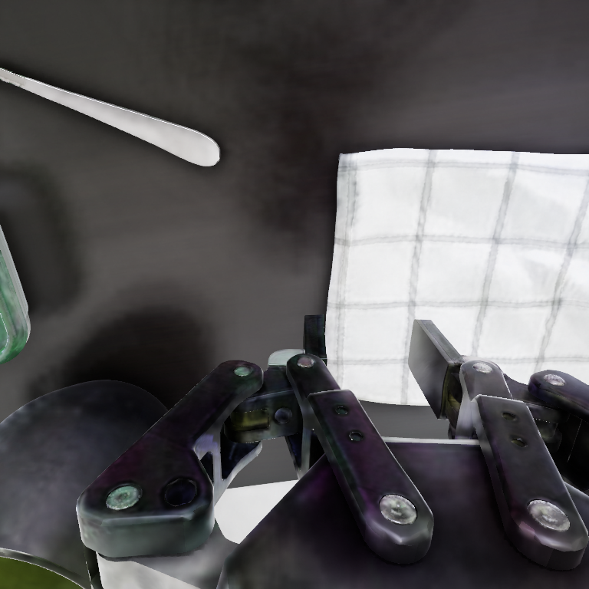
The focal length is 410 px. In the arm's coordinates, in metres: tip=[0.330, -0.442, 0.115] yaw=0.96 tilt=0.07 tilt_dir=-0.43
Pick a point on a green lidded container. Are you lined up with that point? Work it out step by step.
Green lidded container: at (17, 287)
Where the gripper would land: (349, 290)
Offset right in the picture ≈ -0.159 m
Offset up in the picture ≈ 0.004 m
Picture right, in the arm's axes = (cos(yaw), sin(yaw)) = (cos(0.96), sin(0.96)) = (0.574, 0.819)
Picture up, in the arm's axes = (-sin(yaw), cos(yaw)) = (-0.819, 0.574)
Move = offset right × picture right + offset up × picture up = -0.159 × (0.574, 0.819) + 0.004 × (-0.819, 0.574) = (-0.095, -0.128) m
Goal = tip + move = (0.330, -0.442) + (-0.095, -0.128) = (0.235, -0.570) m
Length of the move = √((-0.095)² + (-0.128)²) = 0.159 m
Lined up (within 0.02 m)? 0.159 ≥ 0.02, so no
